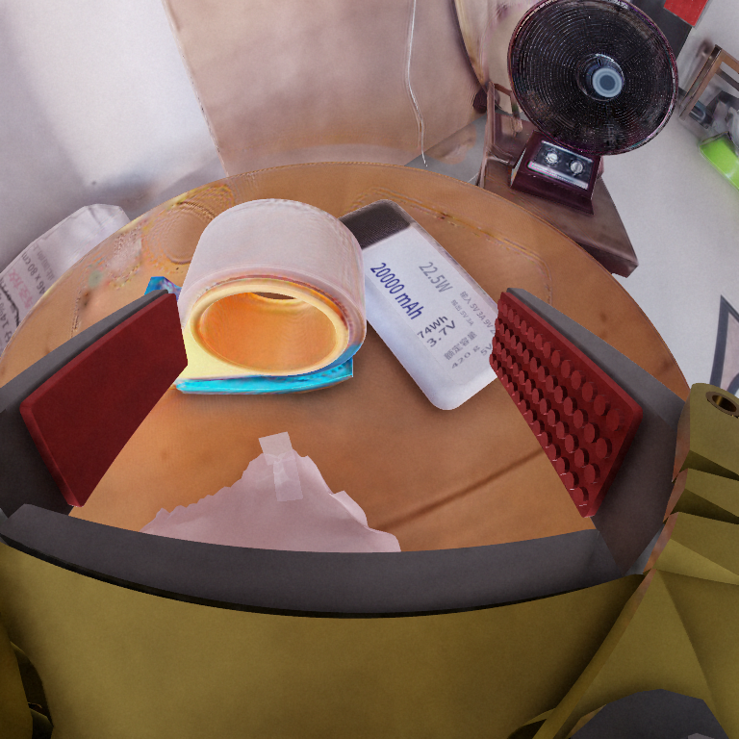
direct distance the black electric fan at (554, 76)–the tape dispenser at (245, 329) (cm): 61.9
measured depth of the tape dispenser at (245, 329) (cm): 20.4
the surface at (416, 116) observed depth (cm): 99.1
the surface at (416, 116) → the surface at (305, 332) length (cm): 112.7
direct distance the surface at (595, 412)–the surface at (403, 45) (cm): 113.3
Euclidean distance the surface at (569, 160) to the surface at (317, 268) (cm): 64.0
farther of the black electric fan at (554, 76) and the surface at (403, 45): surface at (403, 45)
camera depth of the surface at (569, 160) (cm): 52.9
